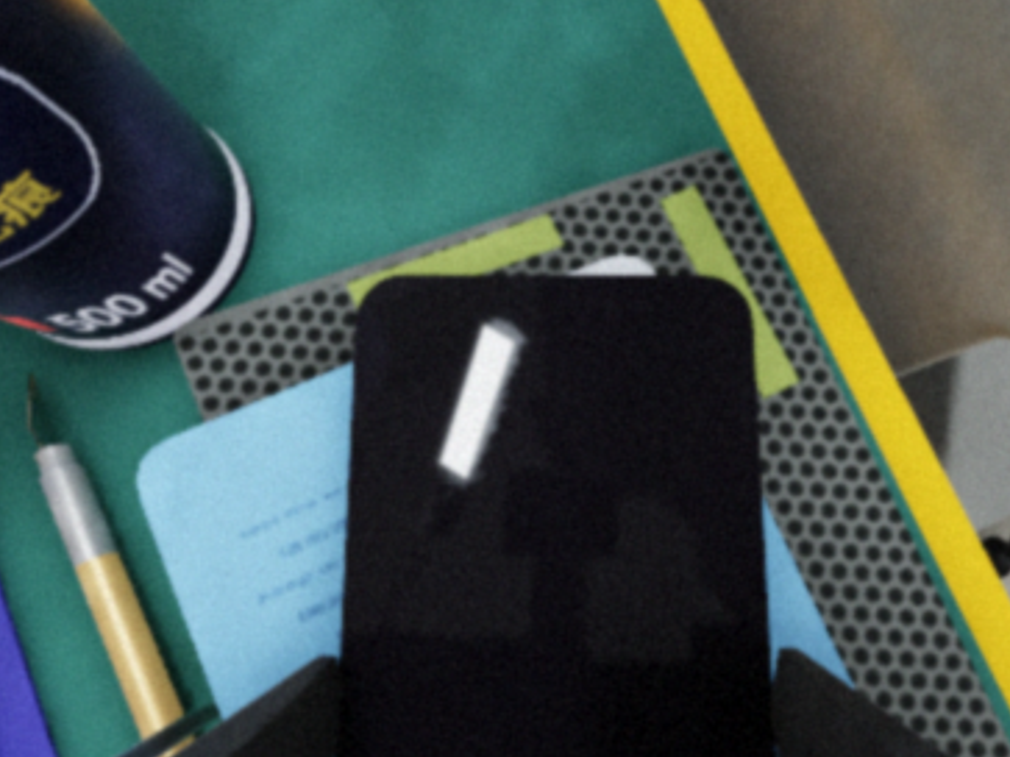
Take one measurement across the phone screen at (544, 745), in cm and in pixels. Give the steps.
True size ≈ 7.5 cm
Edge pixels: (336, 745), (775, 745)
Apparent size = 775 - 336 = 439 px
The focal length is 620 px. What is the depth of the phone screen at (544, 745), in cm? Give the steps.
Depth = focal length · true size / apparent size = 620 · 7.5 / 439 = 10.6 cm
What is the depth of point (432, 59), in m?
0.165
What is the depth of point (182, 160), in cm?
12.6
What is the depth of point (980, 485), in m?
0.521
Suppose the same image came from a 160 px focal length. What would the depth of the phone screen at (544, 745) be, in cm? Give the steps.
Depth = focal length · true size / apparent size = 160 · 7.5 / 439 = 2.7 cm
